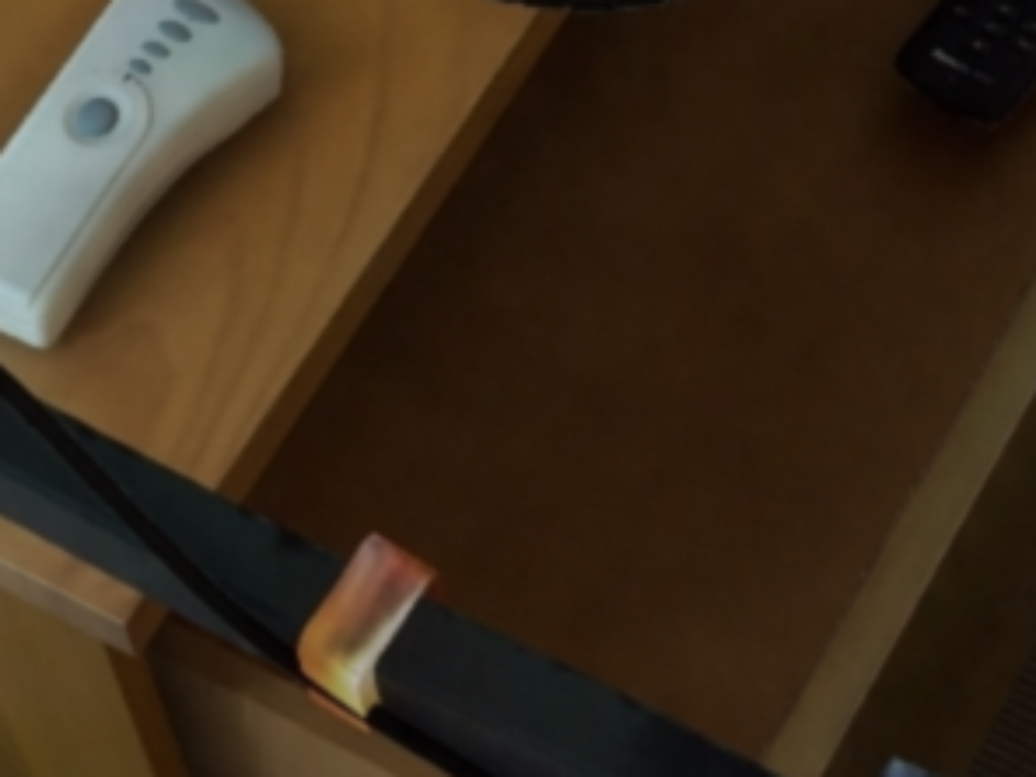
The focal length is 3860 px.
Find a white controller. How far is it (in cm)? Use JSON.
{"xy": [148, 50], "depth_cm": 124.5}
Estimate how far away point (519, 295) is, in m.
1.47
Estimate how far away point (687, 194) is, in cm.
148.4
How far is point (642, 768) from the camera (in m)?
0.67
